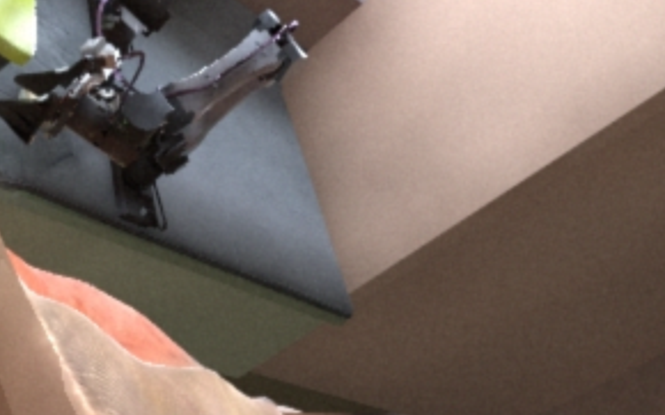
Let me know whether point (104,49) is farther from the camera than 1.8 m. Return a boolean. false
Between point (33,37) and point (108,81), how far is it (meters)? ~0.14 m
Estimate the extra distance from the camera to point (189,136) compared with point (81,122). I need it in meters. ~0.27 m
distance from point (81,122) to point (189,136) (meters)? ~0.29 m
Are the camera and point (241,67) separated by more than 0.58 m? Return a boolean. true
Find the distance between point (33,37) and the camera. I need it in meters. ~1.29 m
What's the depth of point (129,209) in this frame (meters)? ~1.44 m
What's the distance between point (104,49) and point (129,209) (meters)? ~0.40 m
